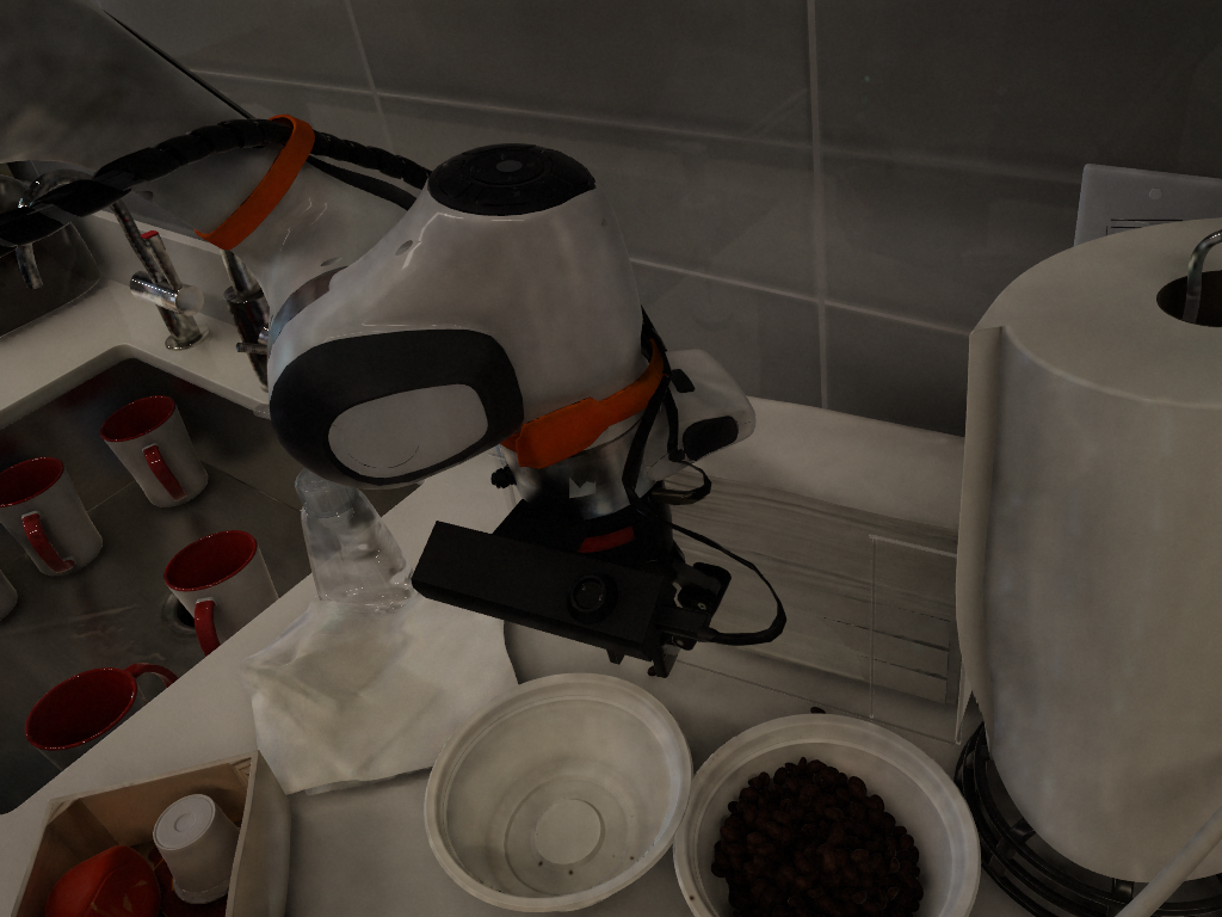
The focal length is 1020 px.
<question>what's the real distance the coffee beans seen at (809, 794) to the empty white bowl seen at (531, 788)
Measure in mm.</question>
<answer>176 mm.</answer>
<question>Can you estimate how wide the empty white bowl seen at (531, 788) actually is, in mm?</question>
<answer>154 mm.</answer>
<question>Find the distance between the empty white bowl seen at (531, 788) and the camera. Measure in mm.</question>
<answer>636 mm.</answer>
